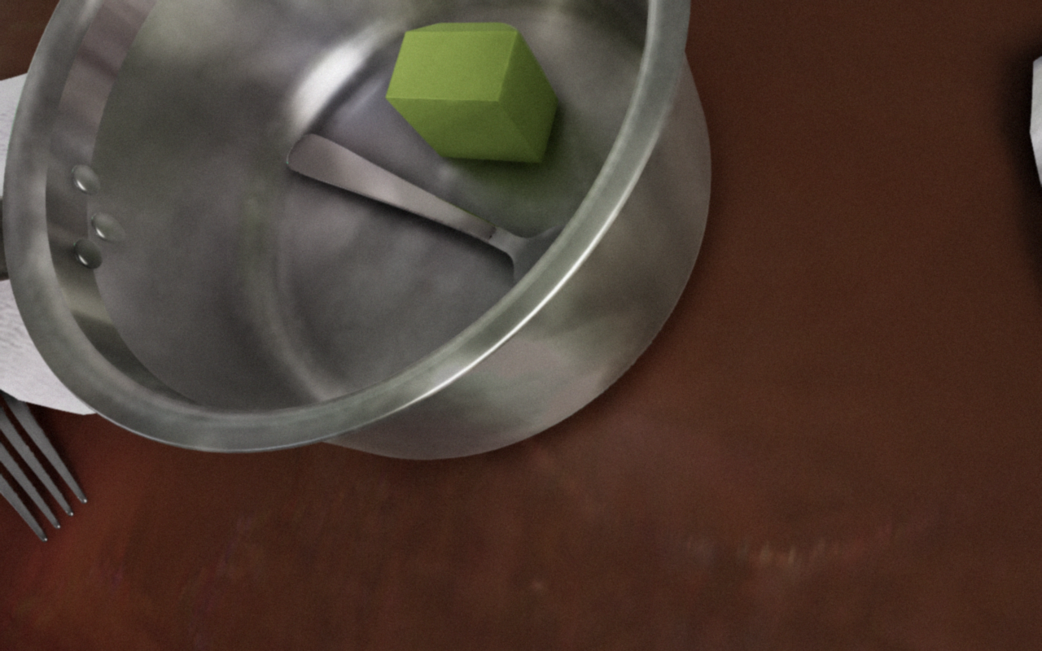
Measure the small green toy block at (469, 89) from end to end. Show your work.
Actual span ≈ 4.5 cm
Edges: (389, 84), (556, 95)
Span in pixels = √((556 - 389)² + (95 - 84)²) = 167 px
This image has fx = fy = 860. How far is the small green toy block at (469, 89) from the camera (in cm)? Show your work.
Depth = focal length × actual span / span in pixels = 860 × 4.5 / 167 = 23.2 cm
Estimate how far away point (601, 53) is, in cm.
23.7
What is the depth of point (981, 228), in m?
0.19
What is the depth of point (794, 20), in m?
0.22
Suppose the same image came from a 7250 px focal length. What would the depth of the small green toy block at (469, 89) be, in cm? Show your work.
Depth = focal length × actual span / span in pixels = 7250 × 4.5 / 167 = 195.4 cm
